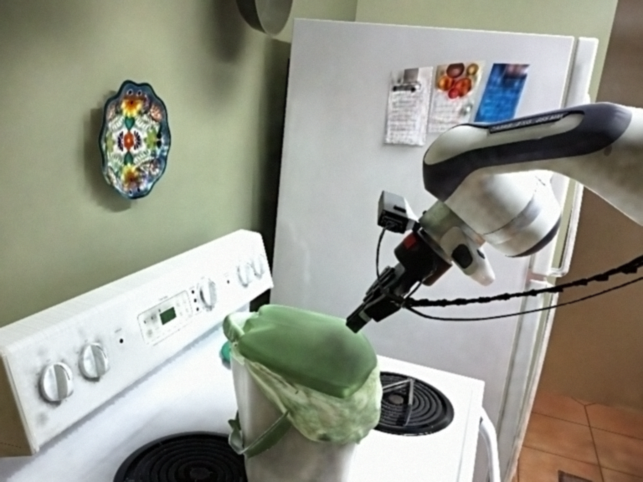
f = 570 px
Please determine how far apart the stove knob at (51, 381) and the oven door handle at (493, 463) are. About 0.815 m.
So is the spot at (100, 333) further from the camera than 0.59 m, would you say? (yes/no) yes
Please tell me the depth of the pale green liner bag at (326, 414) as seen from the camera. I'd estimate 0.717 m.
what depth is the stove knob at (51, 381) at Somewhere near 0.747 m.
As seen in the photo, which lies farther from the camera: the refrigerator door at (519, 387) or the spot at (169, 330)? I think the refrigerator door at (519, 387).
